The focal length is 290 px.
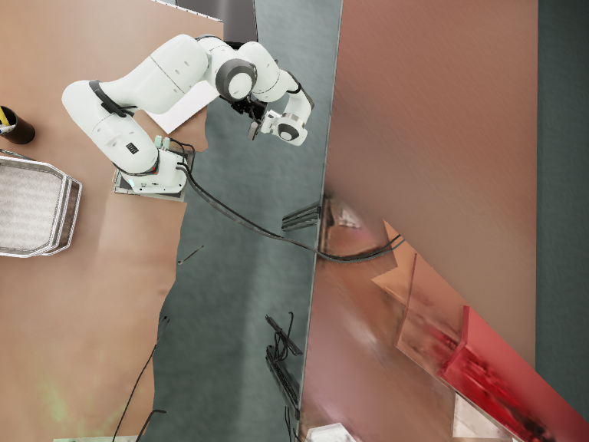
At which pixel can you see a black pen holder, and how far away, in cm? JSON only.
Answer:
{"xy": [23, 132], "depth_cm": 92.4}

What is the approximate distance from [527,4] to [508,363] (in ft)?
6.64

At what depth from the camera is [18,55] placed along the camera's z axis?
0.98 metres

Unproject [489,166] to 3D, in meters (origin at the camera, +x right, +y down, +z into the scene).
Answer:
(1.028, -0.289, 1.526)

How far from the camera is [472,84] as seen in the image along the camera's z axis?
1547 mm

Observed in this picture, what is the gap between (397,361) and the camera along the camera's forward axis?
1274 millimetres

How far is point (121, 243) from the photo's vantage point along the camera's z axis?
3.344 feet

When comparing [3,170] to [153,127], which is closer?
[3,170]

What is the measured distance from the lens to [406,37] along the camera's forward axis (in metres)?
1.45

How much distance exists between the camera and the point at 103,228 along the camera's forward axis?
3.309ft

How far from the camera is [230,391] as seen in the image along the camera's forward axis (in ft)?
5.81

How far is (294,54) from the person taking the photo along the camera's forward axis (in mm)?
2100

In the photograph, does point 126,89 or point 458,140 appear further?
point 458,140

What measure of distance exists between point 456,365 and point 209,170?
5.545 ft

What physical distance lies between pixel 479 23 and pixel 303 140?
1.31 metres

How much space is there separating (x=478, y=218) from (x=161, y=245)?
4.861ft

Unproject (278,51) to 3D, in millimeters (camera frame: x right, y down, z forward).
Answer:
(-118, -1205, 2065)

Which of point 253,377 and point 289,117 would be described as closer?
point 289,117
